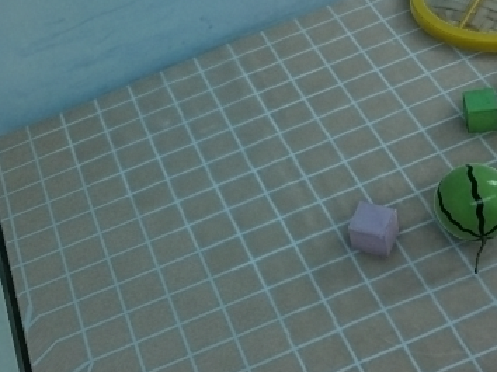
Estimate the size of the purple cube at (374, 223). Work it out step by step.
Actual size ~ 5.0 cm
Edge pixels: (367, 252), (379, 204)
Apparent size = sqrt((379 - 367)**2 + (252 - 204)**2) = 49 px
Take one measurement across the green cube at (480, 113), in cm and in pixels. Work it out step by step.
Actual size ~ 4.6 cm
Edge pixels: (478, 89), (483, 131)
Apparent size = sqrt((483 - 478)**2 + (131 - 89)**2) = 42 px
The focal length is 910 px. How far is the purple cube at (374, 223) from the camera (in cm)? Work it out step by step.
Distance = focal length * actual size / apparent size = 910 * 5.0 / 49 = 92.9 cm
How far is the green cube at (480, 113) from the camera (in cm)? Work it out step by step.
Distance = focal length * actual size / apparent size = 910 * 4.6 / 42 = 99.7 cm
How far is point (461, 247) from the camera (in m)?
0.909
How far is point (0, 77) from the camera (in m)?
1.145
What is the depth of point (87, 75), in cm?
118.2
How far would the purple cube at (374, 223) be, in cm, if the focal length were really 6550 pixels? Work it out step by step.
Distance = focal length * actual size / apparent size = 6550 * 5.0 / 49 = 668.4 cm
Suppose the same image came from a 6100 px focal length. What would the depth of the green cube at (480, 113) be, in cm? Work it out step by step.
Distance = focal length * actual size / apparent size = 6100 * 4.6 / 42 = 668.1 cm
